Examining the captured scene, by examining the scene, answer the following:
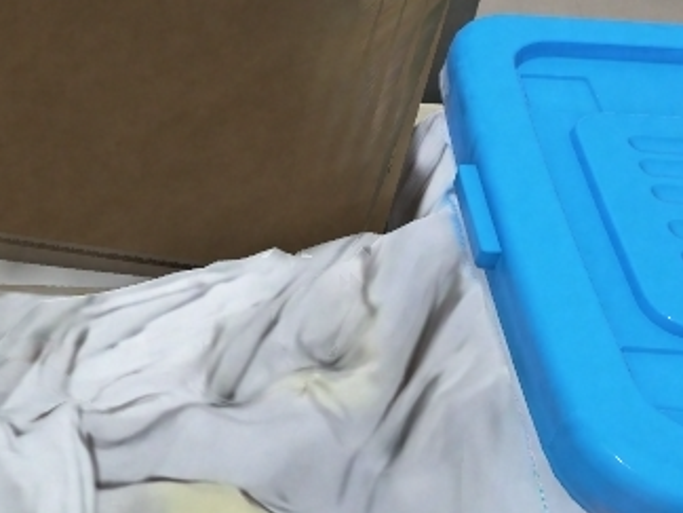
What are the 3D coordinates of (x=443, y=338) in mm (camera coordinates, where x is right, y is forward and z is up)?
(67, 780, -55)

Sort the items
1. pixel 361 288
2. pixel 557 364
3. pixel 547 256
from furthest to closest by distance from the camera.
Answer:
pixel 361 288 → pixel 547 256 → pixel 557 364

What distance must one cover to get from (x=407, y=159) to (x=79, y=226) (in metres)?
0.30

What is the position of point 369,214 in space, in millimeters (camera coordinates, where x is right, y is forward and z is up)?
(21, 870, 32)

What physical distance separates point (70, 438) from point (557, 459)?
289mm

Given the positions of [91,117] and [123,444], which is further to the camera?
[91,117]

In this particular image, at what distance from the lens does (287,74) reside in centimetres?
77.2

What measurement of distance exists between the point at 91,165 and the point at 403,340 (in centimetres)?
25.9

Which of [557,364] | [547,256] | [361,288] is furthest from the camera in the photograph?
[361,288]

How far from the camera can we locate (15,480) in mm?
648

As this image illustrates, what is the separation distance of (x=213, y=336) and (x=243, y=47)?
20.5 cm

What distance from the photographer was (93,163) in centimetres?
81.7

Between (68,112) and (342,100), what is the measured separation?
0.635 feet

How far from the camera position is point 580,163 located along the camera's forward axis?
34.38 inches

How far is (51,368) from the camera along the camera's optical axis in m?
0.77

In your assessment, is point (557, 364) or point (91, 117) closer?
point (557, 364)

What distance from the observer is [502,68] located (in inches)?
36.69

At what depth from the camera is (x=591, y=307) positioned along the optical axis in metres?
0.73

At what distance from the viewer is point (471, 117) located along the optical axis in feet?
2.90

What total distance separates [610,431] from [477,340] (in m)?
0.12

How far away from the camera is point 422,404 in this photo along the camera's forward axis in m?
0.75

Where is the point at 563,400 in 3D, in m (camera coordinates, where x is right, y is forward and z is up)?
(0.126, 0.678, -0.082)
